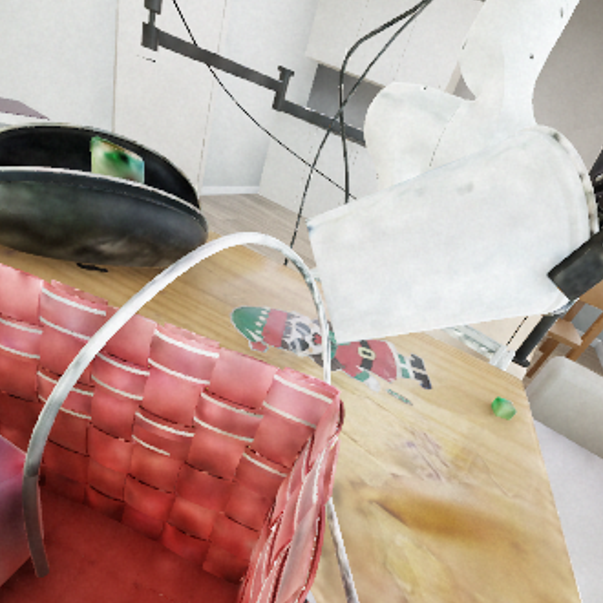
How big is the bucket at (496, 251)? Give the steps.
True size: about 14.1 cm
Edges: (320, 275), (597, 206)
Apparent size = sqrt((597 - 320)^2 + (275 - 206)^2) = 285 px
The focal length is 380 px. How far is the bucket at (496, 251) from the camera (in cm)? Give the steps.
Depth = focal length * true size / apparent size = 380 * 14.1 / 285 = 18.8 cm
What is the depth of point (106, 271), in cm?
27.8
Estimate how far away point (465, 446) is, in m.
0.252
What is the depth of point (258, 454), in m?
0.116
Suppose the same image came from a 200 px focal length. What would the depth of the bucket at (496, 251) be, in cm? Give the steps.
Depth = focal length * true size / apparent size = 200 * 14.1 / 285 = 9.9 cm
